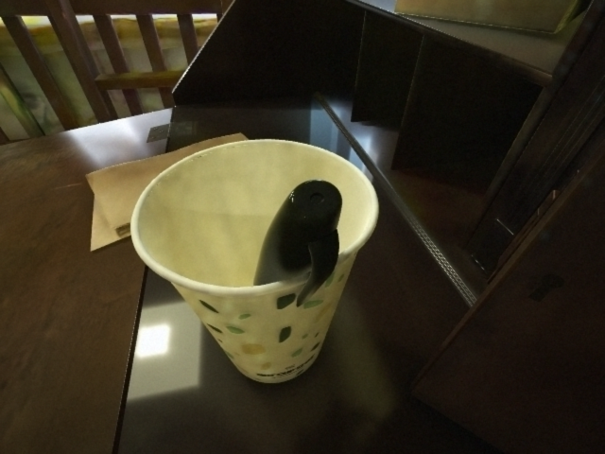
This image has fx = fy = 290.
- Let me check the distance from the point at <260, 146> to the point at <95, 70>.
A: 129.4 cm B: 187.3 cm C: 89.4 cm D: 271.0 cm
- C
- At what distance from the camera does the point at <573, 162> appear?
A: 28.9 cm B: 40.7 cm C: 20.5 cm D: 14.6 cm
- D
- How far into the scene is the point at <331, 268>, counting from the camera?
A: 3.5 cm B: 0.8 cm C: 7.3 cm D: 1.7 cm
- C
